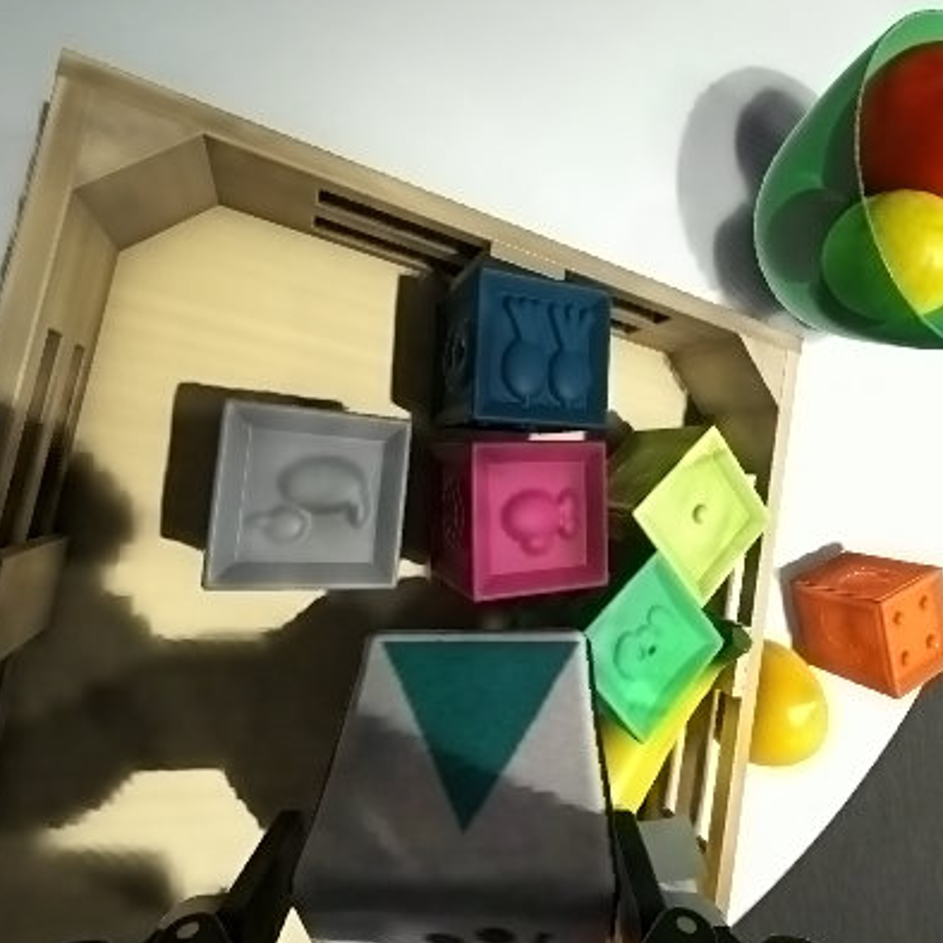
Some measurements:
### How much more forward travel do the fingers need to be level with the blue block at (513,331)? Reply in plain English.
0.019 m.

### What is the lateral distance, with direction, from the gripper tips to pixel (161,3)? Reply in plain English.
It's 0.112 m left.

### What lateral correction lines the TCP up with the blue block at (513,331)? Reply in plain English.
Should be 0.016 m right.

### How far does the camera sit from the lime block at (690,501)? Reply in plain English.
Somewhere near 0.220 m.

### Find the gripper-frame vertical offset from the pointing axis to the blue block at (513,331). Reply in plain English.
Move 0.155 m up.

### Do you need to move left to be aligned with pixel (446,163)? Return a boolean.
true

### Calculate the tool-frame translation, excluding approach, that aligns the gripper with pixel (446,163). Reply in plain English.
It's 0.012 m left and 0.242 m up in the gripper's frame.

